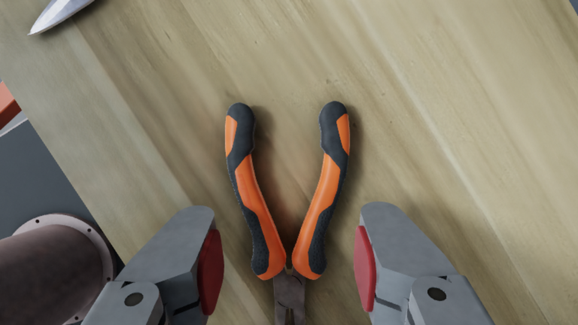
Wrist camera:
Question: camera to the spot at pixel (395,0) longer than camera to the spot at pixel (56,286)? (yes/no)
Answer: no

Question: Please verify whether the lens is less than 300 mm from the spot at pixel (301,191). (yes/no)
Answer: yes

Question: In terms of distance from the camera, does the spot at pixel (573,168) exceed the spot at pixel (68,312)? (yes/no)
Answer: no

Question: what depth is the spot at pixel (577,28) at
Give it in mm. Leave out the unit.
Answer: 195

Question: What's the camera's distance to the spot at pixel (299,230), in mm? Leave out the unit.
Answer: 203

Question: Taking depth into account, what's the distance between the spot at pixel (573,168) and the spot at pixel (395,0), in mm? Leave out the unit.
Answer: 140

